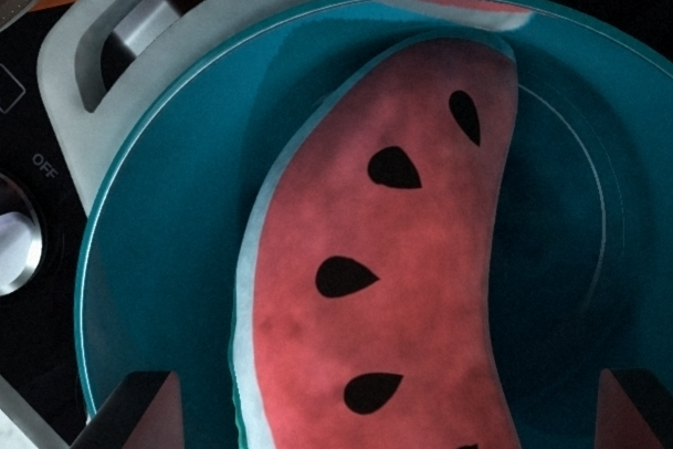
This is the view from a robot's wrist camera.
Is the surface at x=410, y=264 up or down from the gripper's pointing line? Up.
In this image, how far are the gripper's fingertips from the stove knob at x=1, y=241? 14.8cm.
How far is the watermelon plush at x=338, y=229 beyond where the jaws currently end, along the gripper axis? 2.9cm.
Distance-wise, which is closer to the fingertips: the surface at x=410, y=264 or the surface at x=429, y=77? The surface at x=410, y=264.
